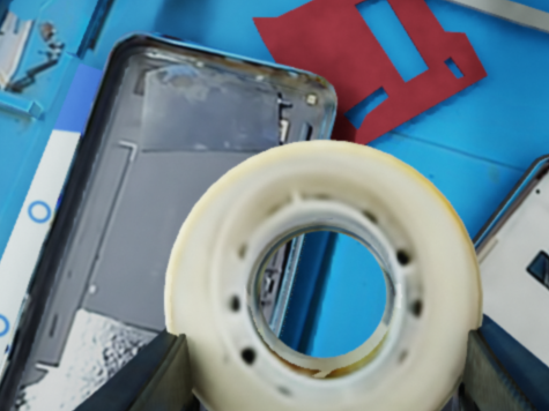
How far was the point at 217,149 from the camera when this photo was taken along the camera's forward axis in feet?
0.604

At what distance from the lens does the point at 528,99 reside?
191 mm

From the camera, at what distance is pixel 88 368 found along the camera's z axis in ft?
0.559

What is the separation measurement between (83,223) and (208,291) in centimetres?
10.0

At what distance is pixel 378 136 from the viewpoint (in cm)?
18.7

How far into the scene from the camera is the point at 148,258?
0.581 feet

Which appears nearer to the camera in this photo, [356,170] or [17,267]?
[356,170]

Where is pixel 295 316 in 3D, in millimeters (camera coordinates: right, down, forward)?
(7, 36, 178)

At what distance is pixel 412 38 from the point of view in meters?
0.195

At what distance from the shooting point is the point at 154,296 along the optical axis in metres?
0.174

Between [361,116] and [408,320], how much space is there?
0.114 meters

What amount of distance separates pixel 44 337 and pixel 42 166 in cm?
5.5

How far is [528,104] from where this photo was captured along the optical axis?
191 millimetres

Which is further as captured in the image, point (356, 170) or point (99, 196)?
point (99, 196)

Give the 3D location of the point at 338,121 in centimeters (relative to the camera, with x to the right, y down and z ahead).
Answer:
(2.2, -2.8, 18.9)

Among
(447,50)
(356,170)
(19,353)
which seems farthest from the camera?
(447,50)

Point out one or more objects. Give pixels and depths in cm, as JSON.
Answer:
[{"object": "white tape roll", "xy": [328, 410], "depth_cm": 9.0}, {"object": "flat red plate", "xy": [327, 50], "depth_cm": 19.5}]

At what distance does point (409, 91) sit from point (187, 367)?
13.3cm
